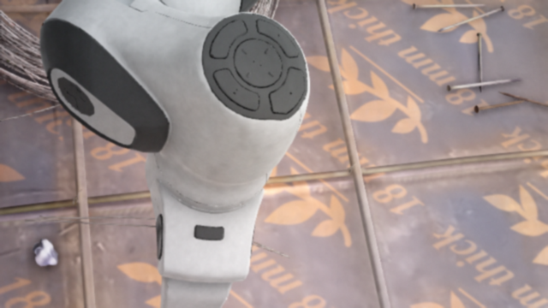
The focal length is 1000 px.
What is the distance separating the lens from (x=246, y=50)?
1.969 ft

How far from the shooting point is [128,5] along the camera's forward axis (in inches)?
24.74

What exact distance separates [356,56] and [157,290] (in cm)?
40.1

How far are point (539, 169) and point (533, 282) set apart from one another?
0.153m

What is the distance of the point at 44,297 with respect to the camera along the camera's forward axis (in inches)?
39.79

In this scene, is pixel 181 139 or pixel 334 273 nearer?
pixel 181 139

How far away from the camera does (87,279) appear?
3.292 ft

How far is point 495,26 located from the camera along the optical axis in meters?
1.321

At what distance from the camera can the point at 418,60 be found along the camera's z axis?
4.151ft

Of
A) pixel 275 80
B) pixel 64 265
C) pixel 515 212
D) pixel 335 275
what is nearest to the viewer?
pixel 275 80

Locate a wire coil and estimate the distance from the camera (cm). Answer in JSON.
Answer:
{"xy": [15, 40], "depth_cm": 107.6}

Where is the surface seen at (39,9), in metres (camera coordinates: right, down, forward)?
(-0.269, -0.166, 1.145)

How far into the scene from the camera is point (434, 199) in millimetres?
1179

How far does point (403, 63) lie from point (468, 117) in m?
0.106

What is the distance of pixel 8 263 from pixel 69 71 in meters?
0.448

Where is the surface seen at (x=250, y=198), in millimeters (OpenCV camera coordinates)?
(-17, 32, 711)

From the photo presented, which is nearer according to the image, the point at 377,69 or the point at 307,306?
the point at 307,306

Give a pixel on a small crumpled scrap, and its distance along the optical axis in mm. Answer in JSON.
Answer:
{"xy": [47, 254], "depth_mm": 1013}

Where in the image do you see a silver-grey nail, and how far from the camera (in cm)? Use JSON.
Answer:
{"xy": [448, 89], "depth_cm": 124.6}

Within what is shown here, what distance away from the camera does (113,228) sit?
1063 millimetres
